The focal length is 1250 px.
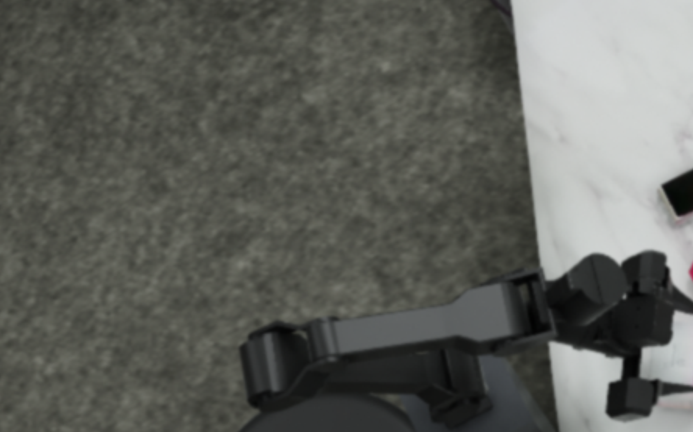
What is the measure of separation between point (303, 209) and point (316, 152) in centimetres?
12.7

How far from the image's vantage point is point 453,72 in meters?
2.566

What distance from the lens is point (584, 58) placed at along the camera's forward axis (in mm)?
1698

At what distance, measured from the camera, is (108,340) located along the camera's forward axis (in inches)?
101.40

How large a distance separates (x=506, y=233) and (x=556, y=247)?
0.792 metres

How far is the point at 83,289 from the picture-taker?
263.4 cm

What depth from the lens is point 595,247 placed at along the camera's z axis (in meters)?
1.600

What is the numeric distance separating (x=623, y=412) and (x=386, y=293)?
1.147m

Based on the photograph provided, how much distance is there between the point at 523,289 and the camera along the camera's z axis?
236.2 centimetres

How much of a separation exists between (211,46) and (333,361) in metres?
1.600

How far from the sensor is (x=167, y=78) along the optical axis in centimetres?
275.6

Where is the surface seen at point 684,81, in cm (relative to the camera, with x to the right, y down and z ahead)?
(44.8, -17.8, 164.5)

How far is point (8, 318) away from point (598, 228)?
1.484m

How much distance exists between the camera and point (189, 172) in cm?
266.0

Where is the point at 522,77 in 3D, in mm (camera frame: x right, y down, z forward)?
(243, -191, 1730)

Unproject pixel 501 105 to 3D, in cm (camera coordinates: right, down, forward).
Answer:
(31.1, -22.2, 251.0)

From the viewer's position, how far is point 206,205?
2.621 metres
